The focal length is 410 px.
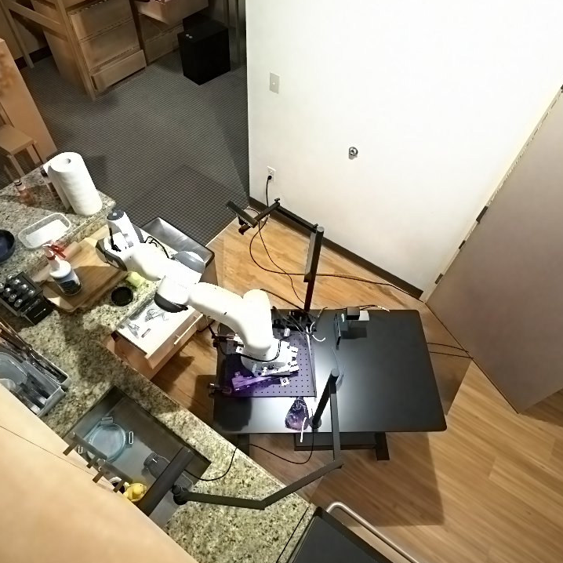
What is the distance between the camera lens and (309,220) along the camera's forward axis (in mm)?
3131

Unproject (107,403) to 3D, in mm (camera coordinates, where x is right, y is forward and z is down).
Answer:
(-724, 1702, 506)

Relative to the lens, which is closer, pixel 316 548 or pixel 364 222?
pixel 316 548

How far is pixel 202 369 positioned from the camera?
261.4 cm

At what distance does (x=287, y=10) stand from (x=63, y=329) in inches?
74.95

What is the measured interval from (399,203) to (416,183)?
0.650 feet

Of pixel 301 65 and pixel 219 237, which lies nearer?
pixel 301 65

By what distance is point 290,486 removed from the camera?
1.126 m

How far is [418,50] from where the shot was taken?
6.075 ft

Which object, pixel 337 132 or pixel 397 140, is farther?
pixel 337 132

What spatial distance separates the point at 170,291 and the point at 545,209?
172.0 centimetres

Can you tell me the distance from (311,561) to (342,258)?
2.664m

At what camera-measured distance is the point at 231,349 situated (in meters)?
1.895

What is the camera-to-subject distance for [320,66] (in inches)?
86.38

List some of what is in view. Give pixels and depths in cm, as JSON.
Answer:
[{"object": "open drawer", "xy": [171, 331], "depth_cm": 186.5}, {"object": "clear plastic container", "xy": [48, 227], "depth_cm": 197.0}, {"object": "white paper towel roll", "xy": [80, 185], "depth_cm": 187.7}]

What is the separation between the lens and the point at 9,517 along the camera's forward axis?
26.5 centimetres

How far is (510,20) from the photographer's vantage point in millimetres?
1582

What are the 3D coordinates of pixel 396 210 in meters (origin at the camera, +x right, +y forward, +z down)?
(0.723, 2.559, -0.446)
